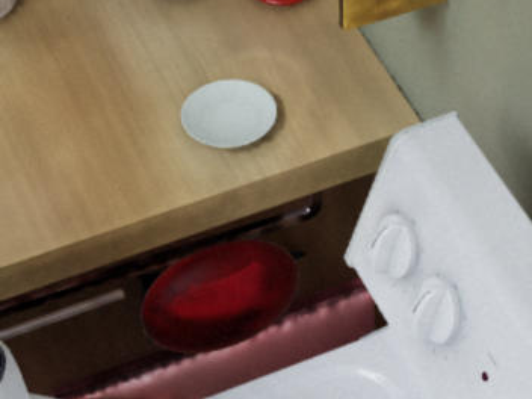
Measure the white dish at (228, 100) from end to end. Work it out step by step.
Physical size ≈ 9.3 cm
Endpoints: (181, 114), (276, 114)
Size in pixels = 276 − 181 = 95 px
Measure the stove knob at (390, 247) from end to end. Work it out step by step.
Physical size ≈ 4.9 cm
Endpoints: (390, 214), (390, 276)
Size in pixels = 276 − 214 = 62 px
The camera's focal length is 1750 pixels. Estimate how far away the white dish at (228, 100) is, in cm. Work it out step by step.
Depth = focal length × physical size ÷ size in pixels = 1750 × 9.3 ÷ 95 = 171.3 cm
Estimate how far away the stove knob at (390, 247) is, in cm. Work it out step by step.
Depth = focal length × physical size ÷ size in pixels = 1750 × 4.9 ÷ 62 = 138.3 cm
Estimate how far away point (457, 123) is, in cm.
138.2
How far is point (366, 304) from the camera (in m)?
1.989
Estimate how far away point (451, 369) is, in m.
1.330
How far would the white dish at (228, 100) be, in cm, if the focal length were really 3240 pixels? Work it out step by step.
Depth = focal length × physical size ÷ size in pixels = 3240 × 9.3 ÷ 95 = 317.2 cm
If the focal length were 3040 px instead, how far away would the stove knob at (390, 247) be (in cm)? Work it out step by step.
Depth = focal length × physical size ÷ size in pixels = 3040 × 4.9 ÷ 62 = 240.3 cm
